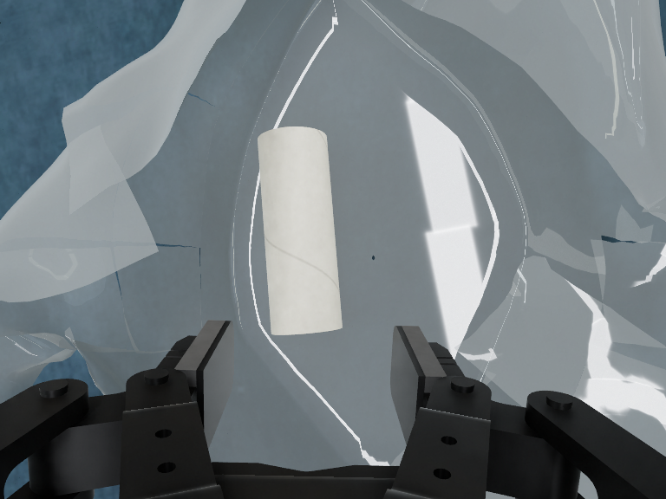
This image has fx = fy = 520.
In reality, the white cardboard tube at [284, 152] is 3.8 cm wide.
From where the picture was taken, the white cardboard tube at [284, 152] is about 27.3 cm away.
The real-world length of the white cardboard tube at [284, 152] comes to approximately 10.8 cm.
